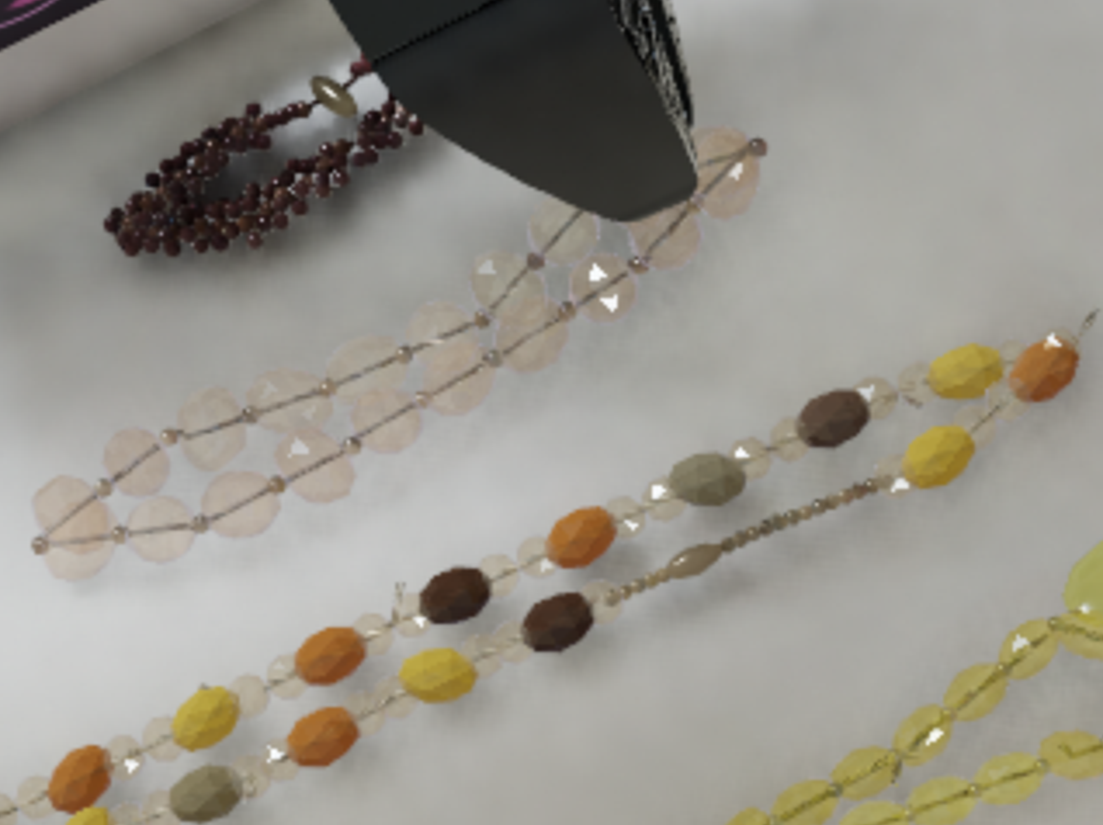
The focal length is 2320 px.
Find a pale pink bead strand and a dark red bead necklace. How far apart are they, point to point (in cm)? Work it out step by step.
Pale pink bead strand: at (376, 389), depth: about 30.7 cm
Dark red bead necklace: at (130, 233), depth: about 33.5 cm
Gap in the image plane: about 4.3 cm
Depth gap = 33.5 - 30.7 = 2.8 cm
Total distance = sqrt(gap in the image plane^2 + depth gap^2) = sqrt(4.3^2 + 2.8^2) = 5.1 cm
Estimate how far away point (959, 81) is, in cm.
32.2
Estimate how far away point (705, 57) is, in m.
0.333
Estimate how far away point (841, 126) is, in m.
0.323
